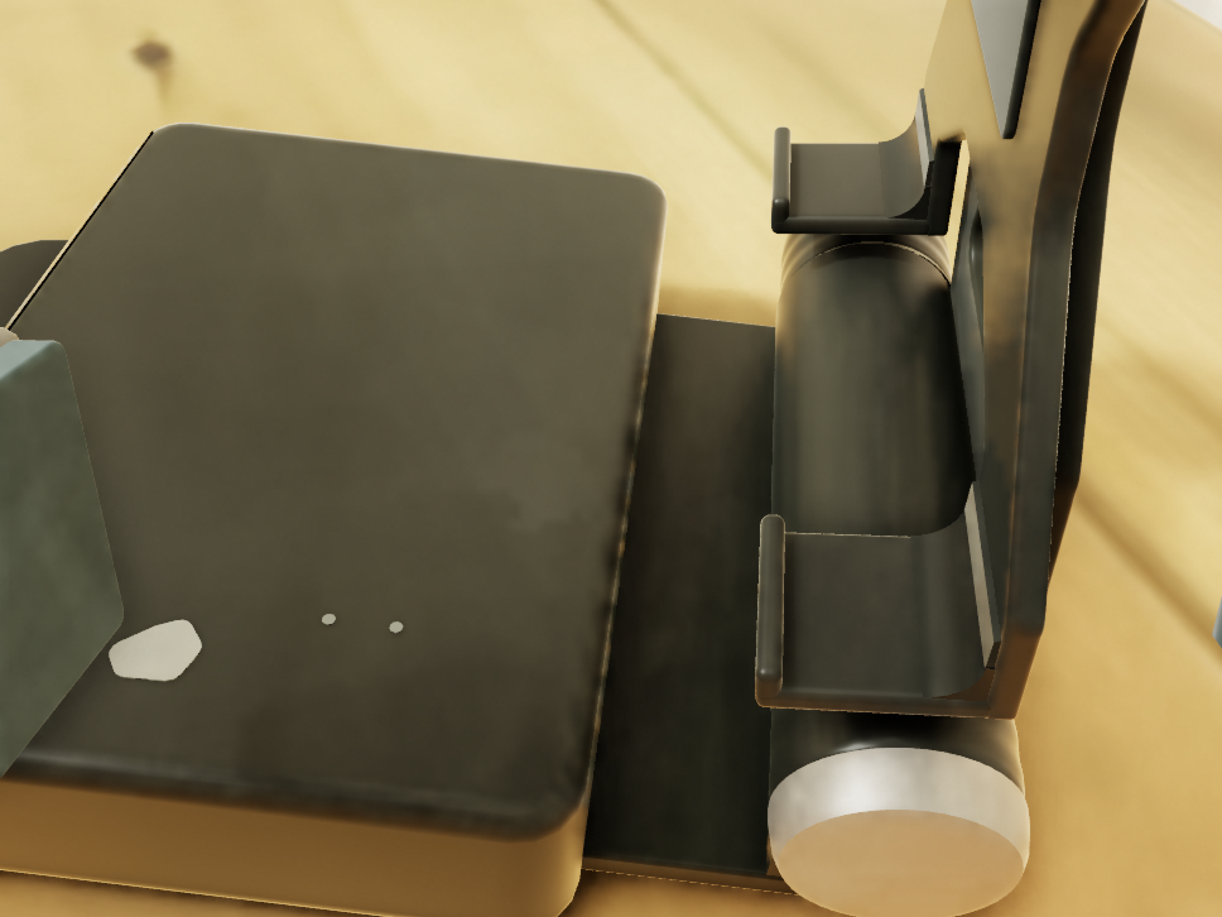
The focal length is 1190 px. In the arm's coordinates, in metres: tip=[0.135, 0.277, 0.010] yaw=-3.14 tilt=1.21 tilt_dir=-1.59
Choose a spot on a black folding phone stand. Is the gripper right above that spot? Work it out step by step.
Black folding phone stand: at (328, 476)
Spot straight below the gripper: (622, 813)
Offset right in the picture: about -0.031 m
Offset up in the picture: about 0.025 m
Picture right, in the arm's axes = (cos(yaw), sin(yaw)) = (cos(-3.14), sin(-3.14)) = (-1.000, -0.002)
Picture up, in the arm's axes = (-sin(yaw), cos(yaw)) = (0.002, -1.000)
Move = offset right * picture right + offset up * picture up = -0.031 * (-1.000, -0.002) + 0.025 * (0.002, -1.000) = (0.031, -0.025) m
Target = tip + move = (0.135, 0.277) + (0.031, -0.025) = (0.166, 0.252) m
Distance to move = sqrt(0.031^2 + (-0.025)^2) = 0.040 m
Lined up (within 0.02 m)? 0.040 >= 0.02, so no
